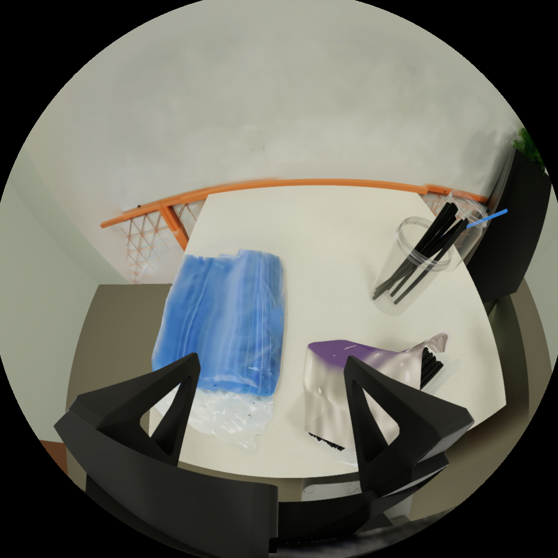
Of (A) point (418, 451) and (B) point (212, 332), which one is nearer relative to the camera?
(A) point (418, 451)

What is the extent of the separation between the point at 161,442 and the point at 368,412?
10.8 cm

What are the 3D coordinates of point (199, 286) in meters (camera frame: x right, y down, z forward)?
(-0.173, 0.017, 0.409)

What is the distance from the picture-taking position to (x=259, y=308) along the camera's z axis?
369mm

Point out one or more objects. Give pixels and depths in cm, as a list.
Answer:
- clear jar (400,283): 27.9 cm

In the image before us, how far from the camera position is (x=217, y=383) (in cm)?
30.2

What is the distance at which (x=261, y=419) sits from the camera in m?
0.280

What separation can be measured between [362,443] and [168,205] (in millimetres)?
941

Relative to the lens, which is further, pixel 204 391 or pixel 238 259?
pixel 238 259

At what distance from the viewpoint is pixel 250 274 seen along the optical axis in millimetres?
412

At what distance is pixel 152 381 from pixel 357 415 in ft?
0.321

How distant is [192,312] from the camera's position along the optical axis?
38.1cm

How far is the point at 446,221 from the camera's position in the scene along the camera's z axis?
0.733 ft

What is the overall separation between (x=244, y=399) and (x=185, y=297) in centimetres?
24.5

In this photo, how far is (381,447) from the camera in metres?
0.064

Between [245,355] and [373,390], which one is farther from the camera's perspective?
[245,355]

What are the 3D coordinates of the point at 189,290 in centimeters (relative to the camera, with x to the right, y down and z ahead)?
(-19.9, 2.5, 41.1)

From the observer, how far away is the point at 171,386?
73 millimetres
